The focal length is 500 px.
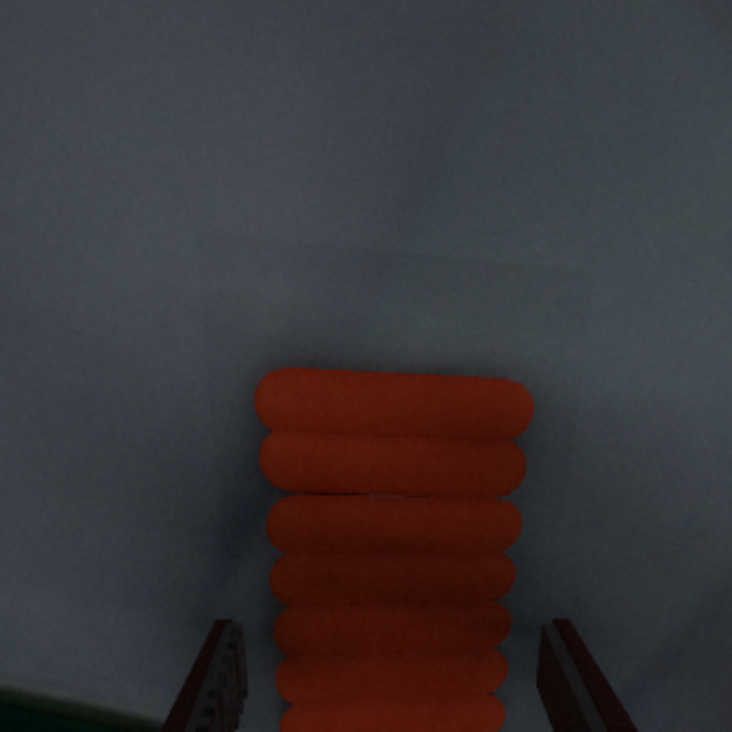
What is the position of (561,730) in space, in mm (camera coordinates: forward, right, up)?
(102, 42, -80)

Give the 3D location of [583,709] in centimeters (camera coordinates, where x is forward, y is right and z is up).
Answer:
(9.2, 4.2, -6.8)

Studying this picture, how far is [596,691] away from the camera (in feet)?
0.31

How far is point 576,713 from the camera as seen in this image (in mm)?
94

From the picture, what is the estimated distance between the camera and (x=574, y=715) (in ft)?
0.31

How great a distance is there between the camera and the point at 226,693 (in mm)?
102

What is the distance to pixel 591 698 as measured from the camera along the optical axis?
0.310ft

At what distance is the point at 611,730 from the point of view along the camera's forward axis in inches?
3.44

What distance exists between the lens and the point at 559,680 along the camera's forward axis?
0.10 meters

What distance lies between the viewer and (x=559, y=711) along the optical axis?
0.338ft

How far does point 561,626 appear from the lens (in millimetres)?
112
